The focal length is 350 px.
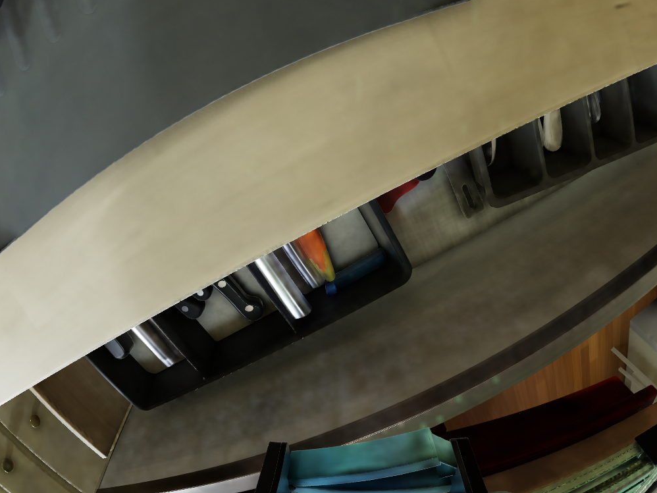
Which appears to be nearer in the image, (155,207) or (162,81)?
(162,81)

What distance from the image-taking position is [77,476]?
0.591 m

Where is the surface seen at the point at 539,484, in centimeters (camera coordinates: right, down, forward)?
(17.3, 20.4, 21.4)

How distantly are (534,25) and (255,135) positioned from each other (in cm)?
9.8

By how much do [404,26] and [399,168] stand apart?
4.4 cm

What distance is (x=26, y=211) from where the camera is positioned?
0.081m

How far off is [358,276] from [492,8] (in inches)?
9.52

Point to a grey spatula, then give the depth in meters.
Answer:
(458, 174), 0.294 meters

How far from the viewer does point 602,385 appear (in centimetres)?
30.2

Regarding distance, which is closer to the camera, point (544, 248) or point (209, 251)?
point (209, 251)

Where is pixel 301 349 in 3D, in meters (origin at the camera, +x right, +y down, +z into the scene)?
(-0.025, 0.094, 0.314)

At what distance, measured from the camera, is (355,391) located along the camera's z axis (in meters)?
0.238

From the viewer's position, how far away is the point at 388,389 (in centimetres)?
22.4

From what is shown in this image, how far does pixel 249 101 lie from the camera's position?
0.094 meters

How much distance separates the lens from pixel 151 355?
0.343 metres

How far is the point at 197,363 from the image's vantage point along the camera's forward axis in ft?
1.000

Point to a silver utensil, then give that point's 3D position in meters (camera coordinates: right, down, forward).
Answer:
[271,268], at (-0.044, 0.017, 0.270)

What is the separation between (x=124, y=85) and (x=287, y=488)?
13.4 cm

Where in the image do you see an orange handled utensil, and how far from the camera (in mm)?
(310, 246), 290 mm

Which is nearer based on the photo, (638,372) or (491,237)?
(491,237)
